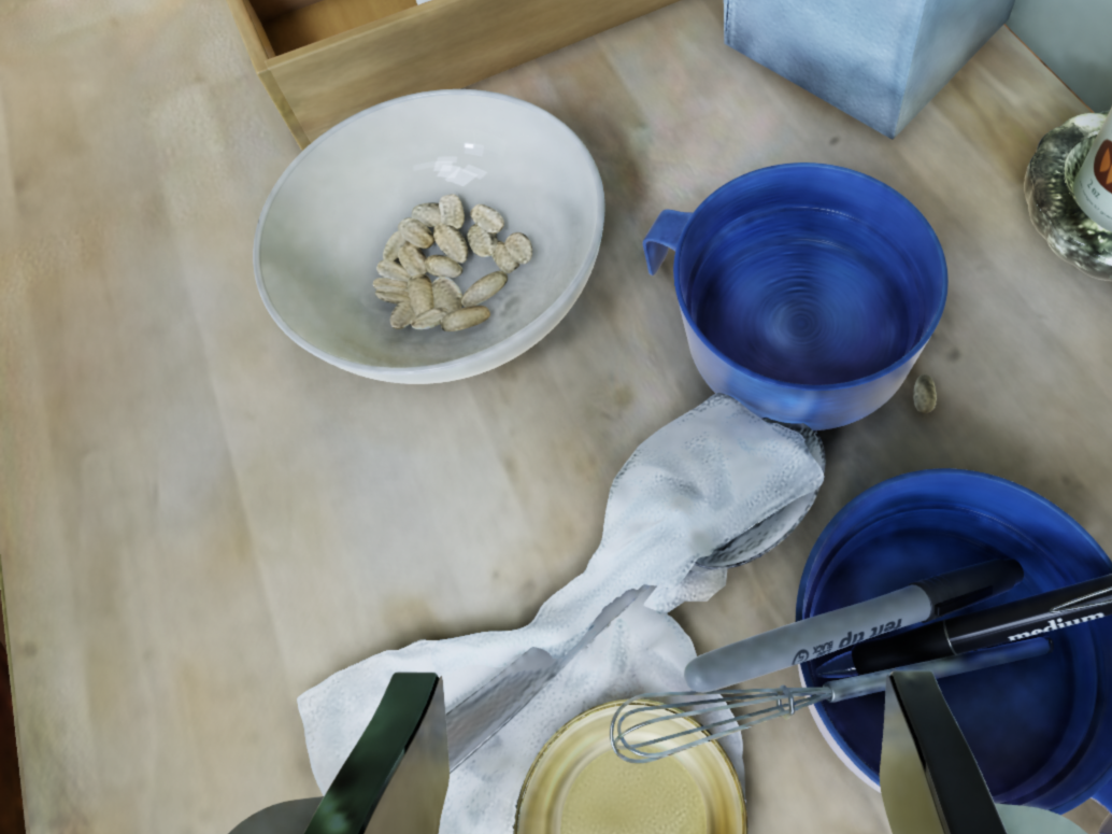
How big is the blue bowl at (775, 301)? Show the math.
Actual span ≈ 10.9 cm
Edge pixels: (690, 351), (932, 227)
Span in pixels = √((932 - 690)² + (351 - 227)²) = 272 px
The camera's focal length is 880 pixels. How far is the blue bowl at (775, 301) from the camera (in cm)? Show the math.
Distance from the camera = focal length · actual span / span in pixels = 880 · 10.9 / 272 = 35.3 cm
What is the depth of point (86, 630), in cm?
33.1
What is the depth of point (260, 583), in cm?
33.8
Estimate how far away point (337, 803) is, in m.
0.109
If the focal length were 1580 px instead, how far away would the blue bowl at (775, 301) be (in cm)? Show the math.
Distance from the camera = focal length · actual span / span in pixels = 1580 · 10.9 / 272 = 63.3 cm
